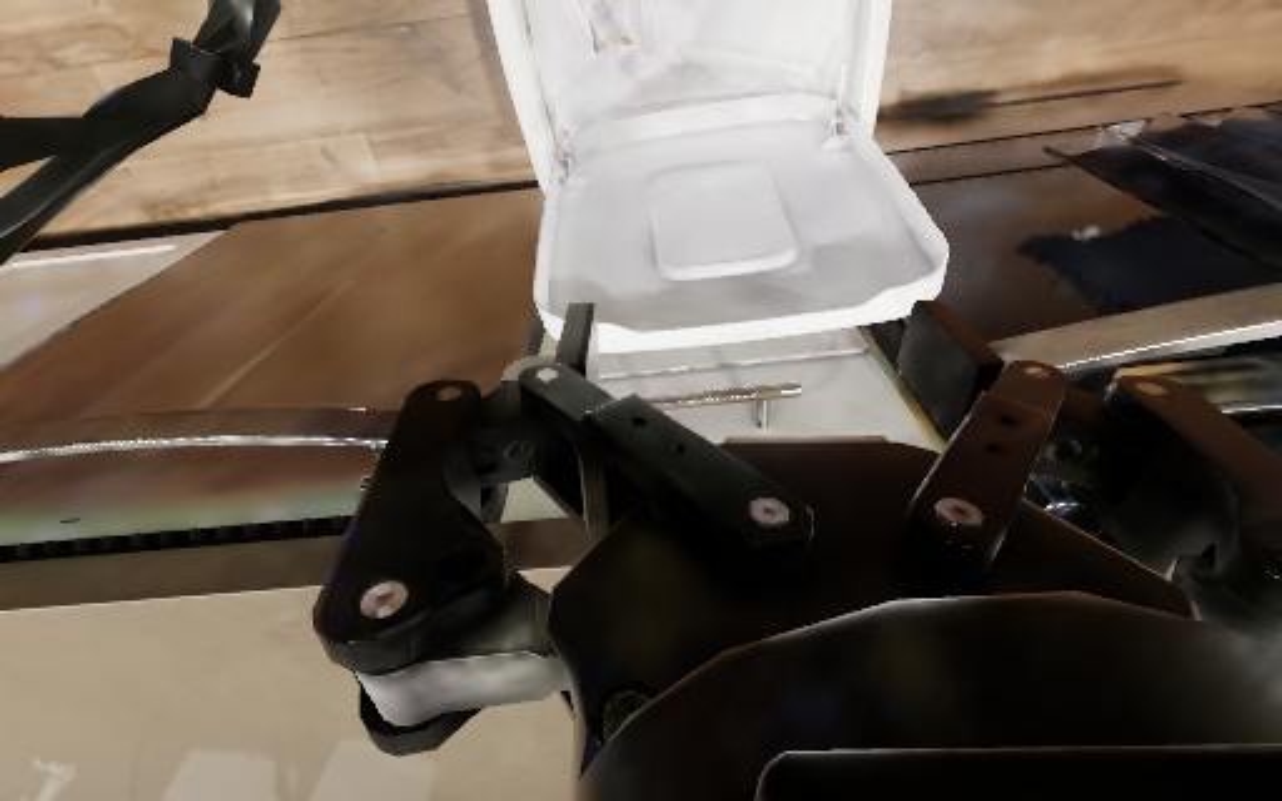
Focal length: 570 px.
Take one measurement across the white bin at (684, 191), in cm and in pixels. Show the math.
True size ≈ 27.8 cm
Edges: (538, 245), (918, 197)
Apparent size = √((918 - 538)² + (245 - 197)²) = 383 px
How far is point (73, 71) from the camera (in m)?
0.965
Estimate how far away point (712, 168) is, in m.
0.502
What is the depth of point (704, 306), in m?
0.372
